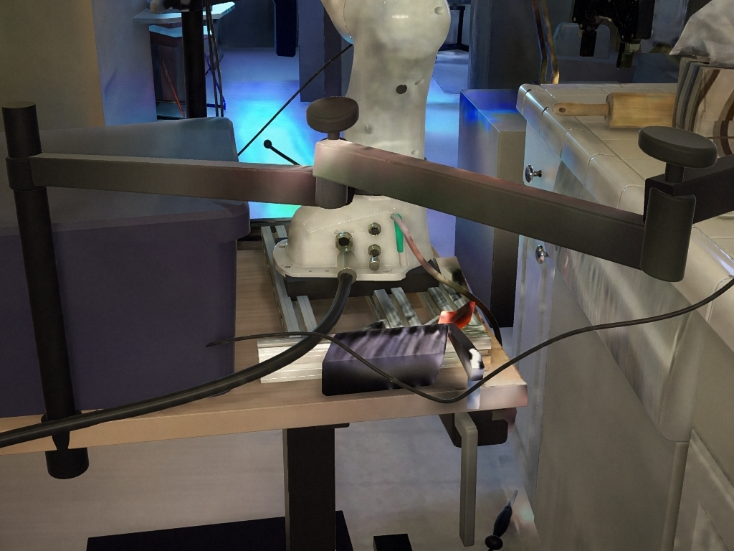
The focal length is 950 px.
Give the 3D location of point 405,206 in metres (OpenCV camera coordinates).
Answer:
(0.051, -0.091, 1.253)

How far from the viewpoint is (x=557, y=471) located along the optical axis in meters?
1.66

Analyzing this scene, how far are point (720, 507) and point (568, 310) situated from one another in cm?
61.0

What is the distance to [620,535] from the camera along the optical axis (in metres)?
1.31

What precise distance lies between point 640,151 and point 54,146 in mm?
836

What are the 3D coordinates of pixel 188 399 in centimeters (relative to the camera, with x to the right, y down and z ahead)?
(-19.3, 13.4, 102.4)

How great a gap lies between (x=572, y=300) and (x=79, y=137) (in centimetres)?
80.2

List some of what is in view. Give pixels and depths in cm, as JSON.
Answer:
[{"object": "wooden rolling pin", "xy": [656, 110], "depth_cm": 150.2}]

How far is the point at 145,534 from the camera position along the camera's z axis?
5.569ft

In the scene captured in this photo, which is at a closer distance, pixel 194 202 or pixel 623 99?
pixel 194 202

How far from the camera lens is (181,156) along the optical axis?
47.39 inches

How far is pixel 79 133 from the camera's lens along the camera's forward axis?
135.2 centimetres

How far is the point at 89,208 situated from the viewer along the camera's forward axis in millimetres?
1003

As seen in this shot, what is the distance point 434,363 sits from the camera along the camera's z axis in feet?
3.52

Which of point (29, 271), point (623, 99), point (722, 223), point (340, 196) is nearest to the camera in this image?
point (340, 196)

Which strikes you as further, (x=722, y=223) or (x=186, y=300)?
(x=722, y=223)

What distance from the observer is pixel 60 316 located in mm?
970

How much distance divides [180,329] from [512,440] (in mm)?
1220
